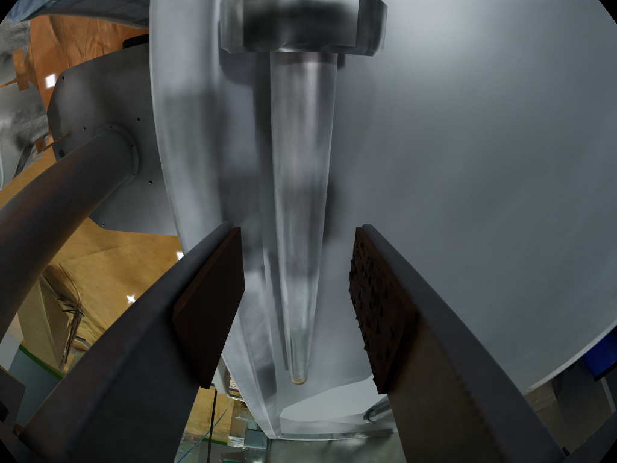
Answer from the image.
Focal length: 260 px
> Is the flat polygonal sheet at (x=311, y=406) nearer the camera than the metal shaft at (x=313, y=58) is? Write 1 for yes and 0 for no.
0
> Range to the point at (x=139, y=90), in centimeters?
Approx. 46.4 cm
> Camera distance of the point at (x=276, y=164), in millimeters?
Approx. 81 mm
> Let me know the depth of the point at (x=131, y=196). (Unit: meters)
Approx. 0.652 m
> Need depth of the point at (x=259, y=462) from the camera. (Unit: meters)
Approx. 0.635 m
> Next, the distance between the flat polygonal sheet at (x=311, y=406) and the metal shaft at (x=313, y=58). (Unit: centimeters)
Approx. 47.6 cm
